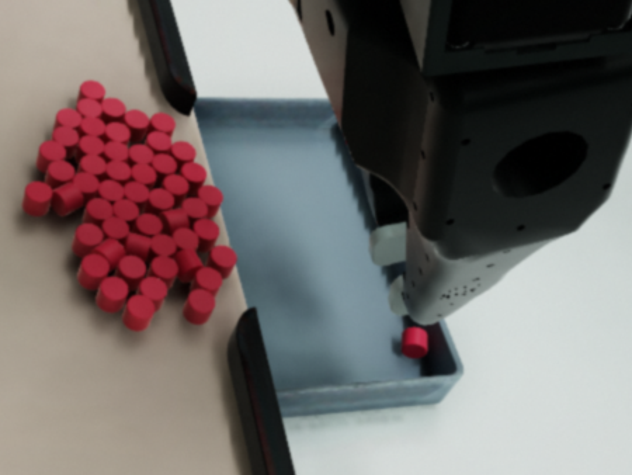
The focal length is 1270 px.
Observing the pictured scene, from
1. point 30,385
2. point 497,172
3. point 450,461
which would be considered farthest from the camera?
point 450,461

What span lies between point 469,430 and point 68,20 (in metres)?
0.135

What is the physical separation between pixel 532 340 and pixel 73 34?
0.133 m

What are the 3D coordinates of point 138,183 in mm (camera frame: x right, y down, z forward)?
(-38, -12, 271)

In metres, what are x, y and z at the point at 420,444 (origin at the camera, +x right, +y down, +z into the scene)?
(0.023, 0.046, 0.283)

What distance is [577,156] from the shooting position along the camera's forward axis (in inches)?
7.55

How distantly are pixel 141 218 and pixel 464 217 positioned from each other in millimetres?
93

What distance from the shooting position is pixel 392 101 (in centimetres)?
18.6

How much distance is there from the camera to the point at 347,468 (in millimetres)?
273

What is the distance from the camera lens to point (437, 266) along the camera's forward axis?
21.6 centimetres

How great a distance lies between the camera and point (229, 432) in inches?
9.76

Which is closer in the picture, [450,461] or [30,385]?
[30,385]

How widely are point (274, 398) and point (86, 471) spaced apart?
1.54 inches

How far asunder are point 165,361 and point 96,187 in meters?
0.041

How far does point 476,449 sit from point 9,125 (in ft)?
0.416

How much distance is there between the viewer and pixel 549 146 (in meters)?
0.197

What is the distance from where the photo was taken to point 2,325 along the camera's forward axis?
24.5 centimetres

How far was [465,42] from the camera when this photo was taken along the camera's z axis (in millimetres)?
164

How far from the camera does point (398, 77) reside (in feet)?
0.597

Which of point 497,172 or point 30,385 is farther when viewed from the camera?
point 30,385

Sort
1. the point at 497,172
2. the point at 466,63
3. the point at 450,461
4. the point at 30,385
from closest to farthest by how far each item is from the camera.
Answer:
the point at 466,63
the point at 497,172
the point at 30,385
the point at 450,461

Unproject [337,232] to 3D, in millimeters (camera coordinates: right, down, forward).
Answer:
(5, -1, 310)

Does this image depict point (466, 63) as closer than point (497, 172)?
Yes
